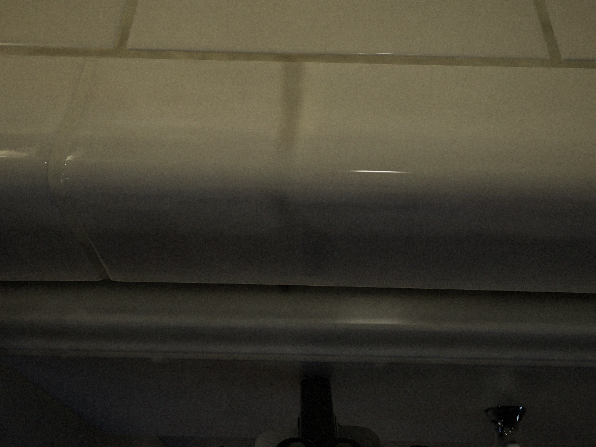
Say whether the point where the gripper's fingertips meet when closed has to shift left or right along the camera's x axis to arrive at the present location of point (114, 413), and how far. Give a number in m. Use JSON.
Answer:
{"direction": "left", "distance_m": 0.083}

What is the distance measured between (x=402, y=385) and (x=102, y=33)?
145 millimetres

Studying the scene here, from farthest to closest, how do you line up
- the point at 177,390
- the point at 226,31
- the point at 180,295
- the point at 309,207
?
the point at 177,390 → the point at 180,295 → the point at 226,31 → the point at 309,207

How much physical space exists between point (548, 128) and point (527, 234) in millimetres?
25

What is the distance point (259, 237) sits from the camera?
14.7 centimetres

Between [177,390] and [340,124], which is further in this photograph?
[177,390]

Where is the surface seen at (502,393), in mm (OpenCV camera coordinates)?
(72, 60, 212)

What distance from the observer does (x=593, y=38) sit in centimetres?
15.6

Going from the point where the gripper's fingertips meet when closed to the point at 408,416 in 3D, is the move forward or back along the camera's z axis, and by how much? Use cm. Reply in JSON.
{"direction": "forward", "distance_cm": 4.2}

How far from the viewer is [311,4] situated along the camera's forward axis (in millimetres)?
162

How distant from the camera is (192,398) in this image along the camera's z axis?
22.8cm

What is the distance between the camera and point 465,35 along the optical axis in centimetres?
15.6

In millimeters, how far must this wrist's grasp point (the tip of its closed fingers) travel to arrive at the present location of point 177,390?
51

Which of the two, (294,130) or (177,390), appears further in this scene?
(177,390)

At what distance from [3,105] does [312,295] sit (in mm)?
97

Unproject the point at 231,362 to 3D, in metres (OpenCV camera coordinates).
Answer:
(-0.021, 0.043, 0.187)

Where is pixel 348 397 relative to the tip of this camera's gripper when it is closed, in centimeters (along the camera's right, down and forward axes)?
(1.3, 0.2, 1.6)

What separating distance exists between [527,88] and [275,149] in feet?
0.21

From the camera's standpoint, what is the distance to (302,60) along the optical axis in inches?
5.97

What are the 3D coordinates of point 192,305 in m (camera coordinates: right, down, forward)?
(-0.031, 0.024, 0.178)

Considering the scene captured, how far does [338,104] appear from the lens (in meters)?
0.14

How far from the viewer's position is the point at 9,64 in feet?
0.49

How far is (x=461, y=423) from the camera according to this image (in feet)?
0.84

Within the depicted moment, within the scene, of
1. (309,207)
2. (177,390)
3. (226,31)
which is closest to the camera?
(309,207)

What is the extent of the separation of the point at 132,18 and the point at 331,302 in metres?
0.10

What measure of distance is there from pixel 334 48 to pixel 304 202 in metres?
0.05

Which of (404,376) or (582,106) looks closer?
(582,106)
